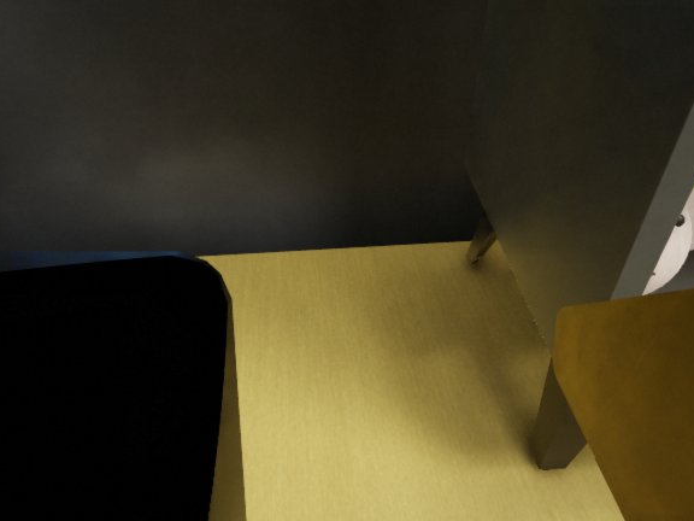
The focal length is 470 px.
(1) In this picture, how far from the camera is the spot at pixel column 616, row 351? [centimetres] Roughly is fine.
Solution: 7 centimetres.
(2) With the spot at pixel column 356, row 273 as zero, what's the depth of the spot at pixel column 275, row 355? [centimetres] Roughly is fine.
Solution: -10 centimetres.
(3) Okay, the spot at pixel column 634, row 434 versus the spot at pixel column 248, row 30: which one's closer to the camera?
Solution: The spot at pixel column 634, row 434.
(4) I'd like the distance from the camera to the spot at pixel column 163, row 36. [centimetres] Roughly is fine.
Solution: 47 centimetres.
